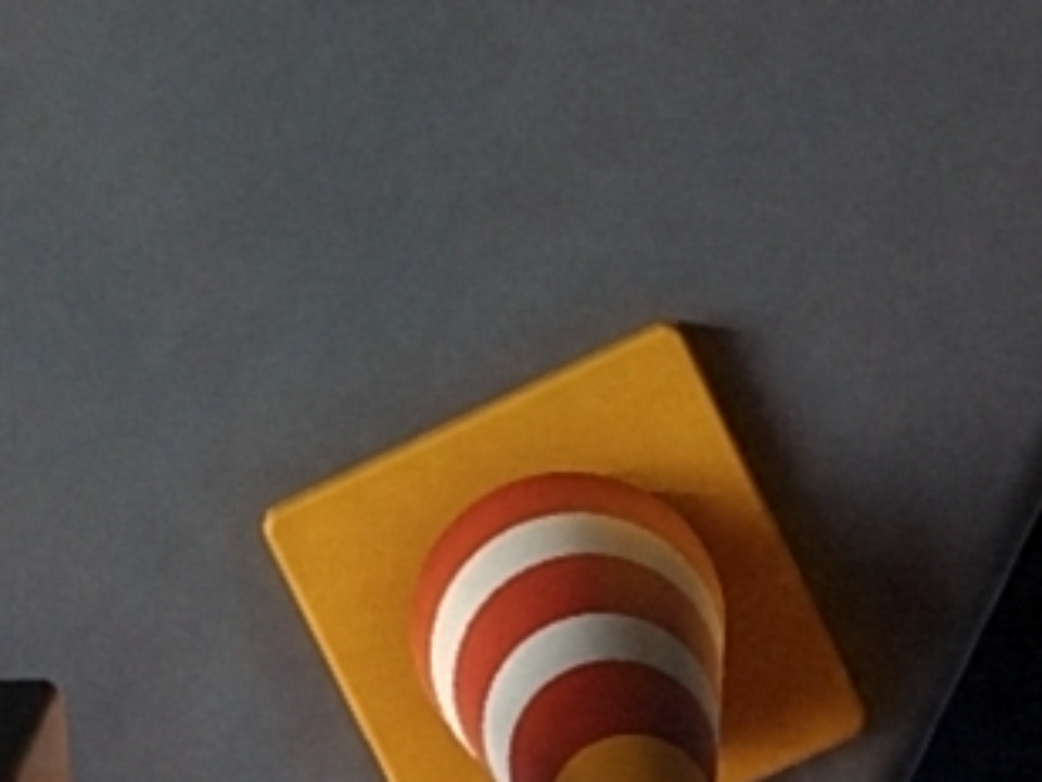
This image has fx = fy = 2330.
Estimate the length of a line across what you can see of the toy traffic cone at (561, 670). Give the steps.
Physical span ≈ 2.8 cm
Endpoints: (378, 758), (792, 560)
Apparent span = sqrt((792 - 378)^2 + (758 - 560)^2) = 459 px
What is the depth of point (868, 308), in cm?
14.1
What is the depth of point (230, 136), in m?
0.141
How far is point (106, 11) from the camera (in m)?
0.140
